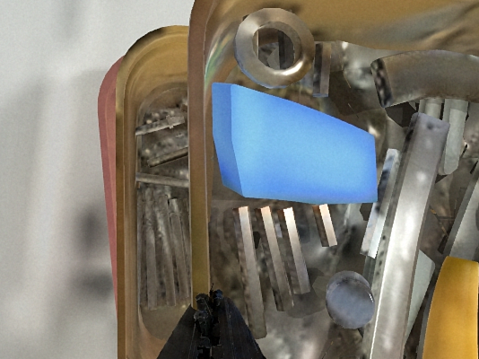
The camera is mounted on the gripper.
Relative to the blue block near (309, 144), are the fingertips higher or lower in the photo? lower
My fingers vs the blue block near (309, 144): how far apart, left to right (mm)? right 27 mm
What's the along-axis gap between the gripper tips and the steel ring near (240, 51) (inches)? 1.6 in
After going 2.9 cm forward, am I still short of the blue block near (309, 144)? yes
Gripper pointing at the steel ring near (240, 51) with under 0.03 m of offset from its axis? no
